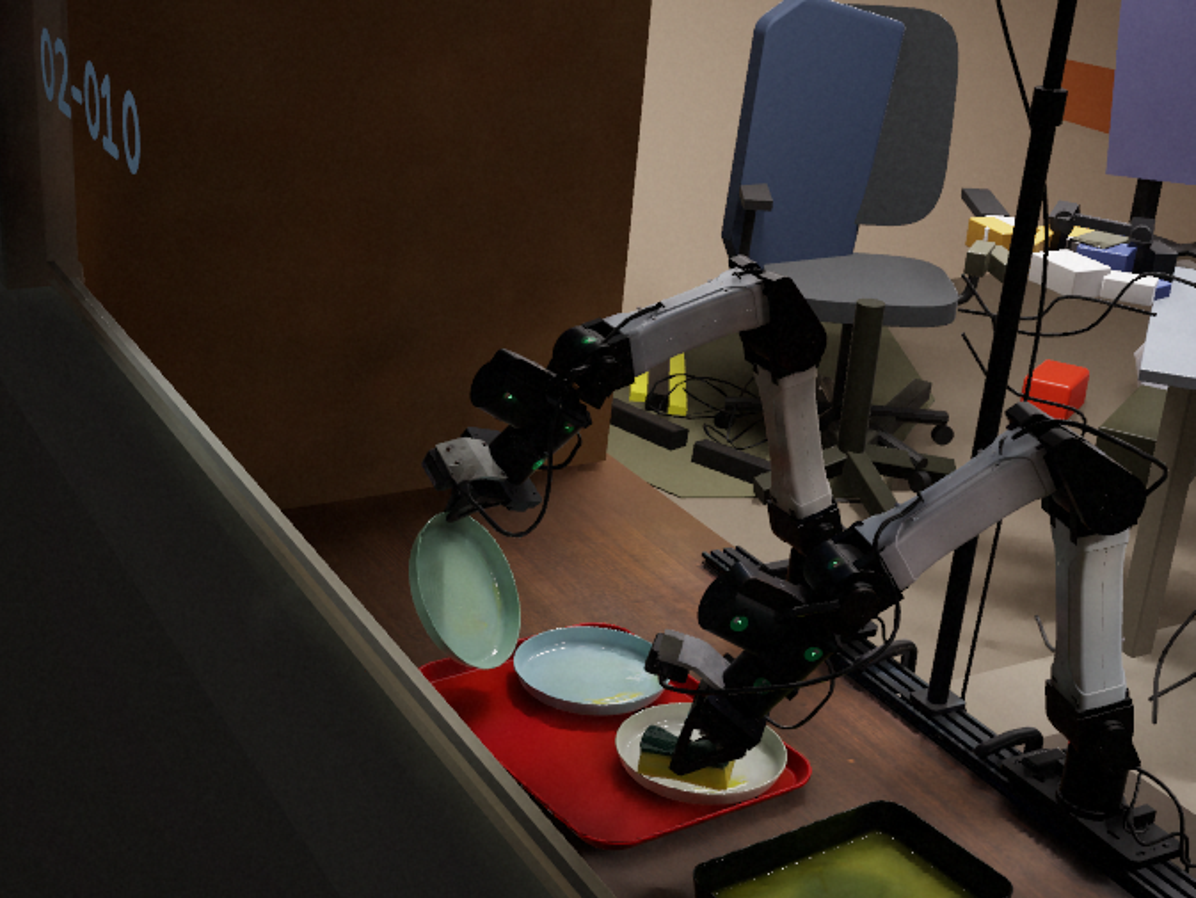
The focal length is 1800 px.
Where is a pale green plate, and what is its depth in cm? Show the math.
Location: (457, 589)
Edge pixels: (433, 516), (494, 668)
Size in pixels = √((494 − 433)² + (668 − 516)²) = 164 px
Actual size ≈ 18.5 cm
Distance from the camera = focal length × actual size / size in pixels = 1800 × 18.5 / 164 = 203.0 cm
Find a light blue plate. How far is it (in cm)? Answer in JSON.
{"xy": [608, 665], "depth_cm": 212.9}
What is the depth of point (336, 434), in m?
2.49
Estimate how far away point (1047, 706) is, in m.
1.82
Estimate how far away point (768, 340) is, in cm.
203.5
